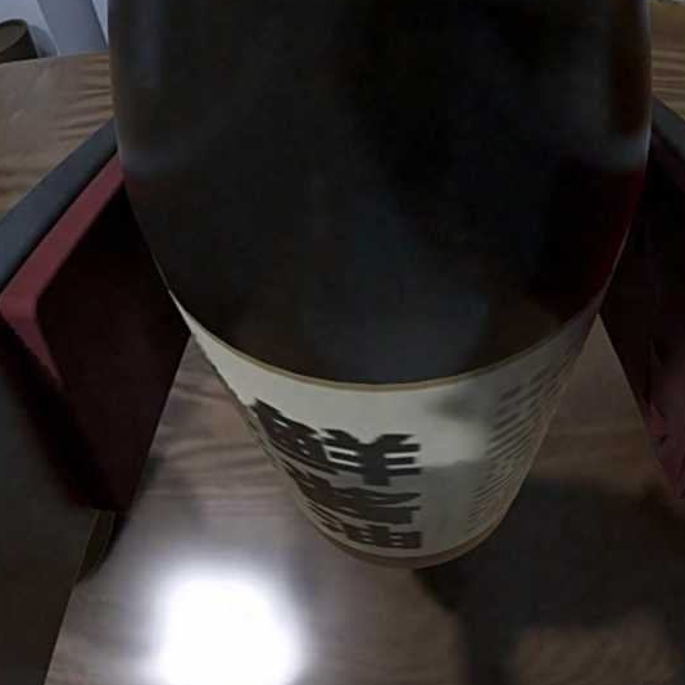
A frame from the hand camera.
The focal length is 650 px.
**Question:** How far is the spot at 296,661 from where the picture was taken? Answer in a sentence.
**Answer:** The photo places the spot at 296,661 at a depth of 16.5cm.

**Question:** Determine whether the spot at 340,633 is positioned farther from the camera than the dark soy sauce bottle at pixel 467,212. Write 1 for yes and 0 for no.
**Answer:** 1

**Question:** The spot at 566,403: less than 30cm from camera? Write 1 for yes and 0 for no.
**Answer:** 1

**Question:** which one is more distant the spot at 607,145 or the spot at 1,194
Answer in a sentence.
**Answer:** Comparing the spot at 607,145 with the spot at 1,194, the object at greater depth is the spot at 1,194.

**Question:** How far does the camera sit from the spot at 279,534? Answer in a sentence.
**Answer:** The range from the camera to the spot at 279,534 is 18.4cm.

**Question:** depth of the spot at 248,69
Answer in a sentence.
**Answer:** The z-distance from the camera to the spot at 248,69 is 2.8cm.

**Question:** Work out how far the spot at 566,403 is from the dark soy sauce bottle at pixel 467,212. Answer in a sentence.
**Answer:** A string stretched from the spot at 566,403 to the dark soy sauce bottle at pixel 467,212 would measure 17.7cm.

